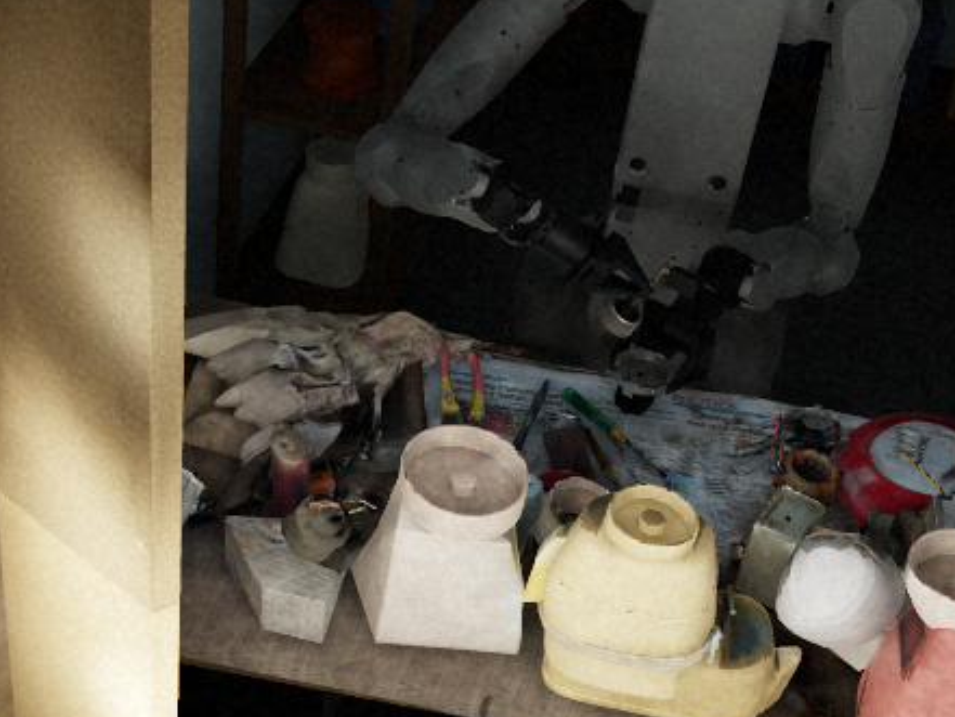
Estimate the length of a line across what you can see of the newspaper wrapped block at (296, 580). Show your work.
True size ~ 13.3 cm
Endpoints: (227, 563), (339, 591)
Apparent size = sqrt((339 - 227)**2 + (591 - 563)**2) = 115 px
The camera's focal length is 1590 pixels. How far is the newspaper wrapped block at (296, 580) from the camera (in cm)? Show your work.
Depth = focal length * true size / apparent size = 1590 * 13.3 / 115 = 183.9 cm
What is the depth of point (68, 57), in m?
1.037
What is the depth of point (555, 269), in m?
2.868
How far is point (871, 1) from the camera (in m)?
2.216
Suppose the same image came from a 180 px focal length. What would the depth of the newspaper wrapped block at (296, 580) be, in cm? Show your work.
Depth = focal length * true size / apparent size = 180 * 13.3 / 115 = 20.8 cm
